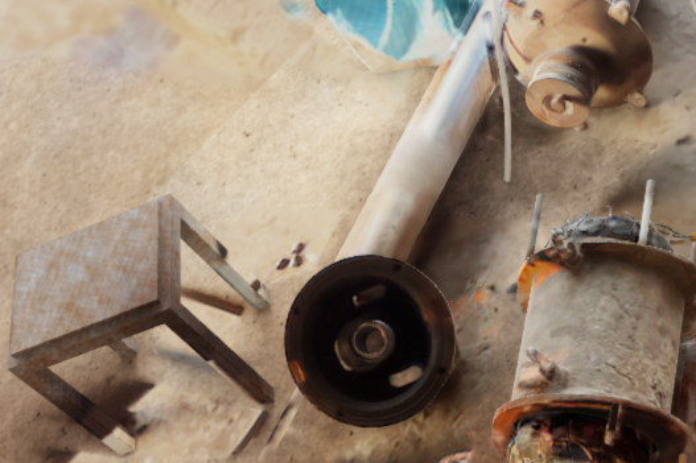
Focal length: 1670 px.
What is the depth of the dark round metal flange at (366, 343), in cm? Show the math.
Real size ≈ 26.1 cm
Edges: (309, 401), (430, 280)
Apparent size = √((430 - 309)² + (401 - 280)²) = 171 px
Distance = focal length · real size / apparent size = 1670 · 26.1 / 171 = 254.9 cm
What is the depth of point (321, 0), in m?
2.978
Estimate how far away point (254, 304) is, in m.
2.842
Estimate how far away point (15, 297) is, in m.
2.664
